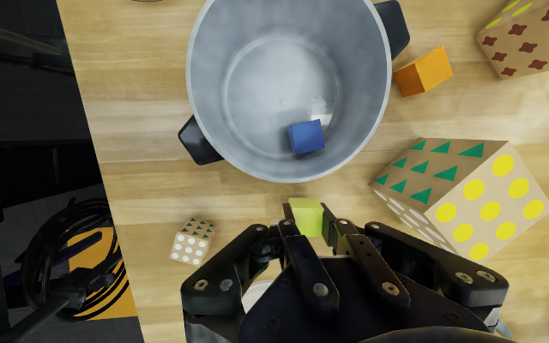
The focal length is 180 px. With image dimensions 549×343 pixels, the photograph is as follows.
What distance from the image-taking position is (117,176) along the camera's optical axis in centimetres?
17.4

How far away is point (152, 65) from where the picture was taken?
0.15 metres

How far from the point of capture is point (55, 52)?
157mm

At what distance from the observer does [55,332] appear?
1.10m

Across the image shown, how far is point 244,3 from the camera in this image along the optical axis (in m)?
0.11

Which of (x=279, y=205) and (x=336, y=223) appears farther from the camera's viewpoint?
(x=279, y=205)

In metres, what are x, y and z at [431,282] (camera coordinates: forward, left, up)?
(0.095, -0.085, -0.060)

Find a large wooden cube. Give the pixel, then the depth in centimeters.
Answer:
(452, 192), 11.9 centimeters

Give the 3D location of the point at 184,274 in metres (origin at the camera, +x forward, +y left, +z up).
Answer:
(0.202, 0.103, -0.119)

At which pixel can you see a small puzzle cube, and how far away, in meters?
[189,237], 0.160 meters

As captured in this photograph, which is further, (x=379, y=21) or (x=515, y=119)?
(x=515, y=119)

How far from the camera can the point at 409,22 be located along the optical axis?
0.516ft

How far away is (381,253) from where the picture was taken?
0.12 meters

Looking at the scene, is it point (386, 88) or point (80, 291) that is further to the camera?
point (80, 291)

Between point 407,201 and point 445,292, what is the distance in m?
0.07

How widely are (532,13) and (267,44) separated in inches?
7.59

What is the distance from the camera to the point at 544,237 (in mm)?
216

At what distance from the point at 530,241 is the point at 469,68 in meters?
0.23

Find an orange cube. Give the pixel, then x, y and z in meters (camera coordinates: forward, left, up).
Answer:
[428, 67], at (0.142, -0.124, 0.084)

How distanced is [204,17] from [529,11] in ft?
0.74
